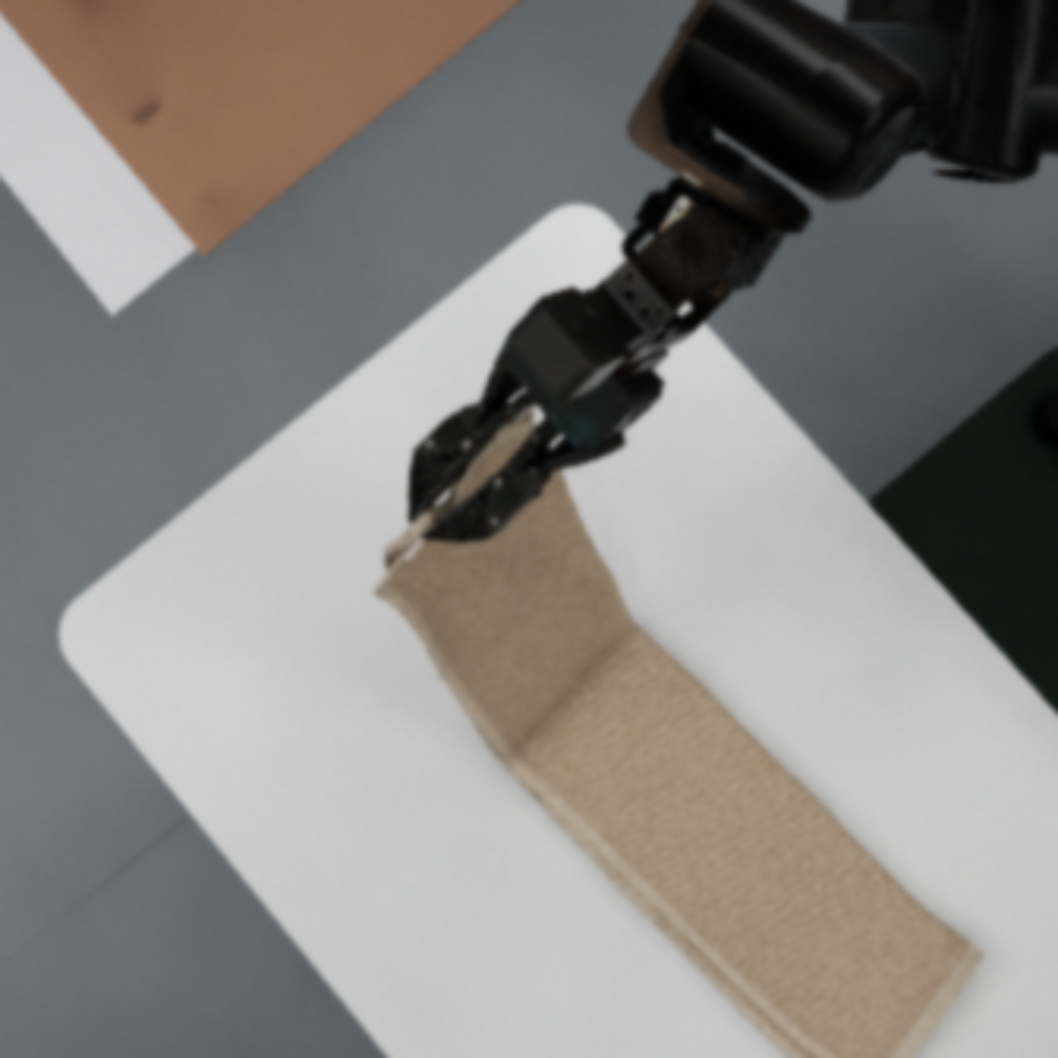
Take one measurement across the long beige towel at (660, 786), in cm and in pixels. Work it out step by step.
Actual size ≈ 16.6 cm
Edge pixels: (582, 851), (739, 722)
Size in the image = √((739 - 582)² + (851 - 722)²) = 203 px
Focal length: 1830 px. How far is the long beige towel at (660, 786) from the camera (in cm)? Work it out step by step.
Depth = focal length · actual size / size in the image = 1830 · 16.6 / 203 = 149.6 cm
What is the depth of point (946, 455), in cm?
201.6
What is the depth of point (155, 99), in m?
2.43
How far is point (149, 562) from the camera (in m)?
1.54
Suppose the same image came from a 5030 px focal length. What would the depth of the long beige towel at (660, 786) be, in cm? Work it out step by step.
Depth = focal length · actual size / size in the image = 5030 · 16.6 / 203 = 411.3 cm
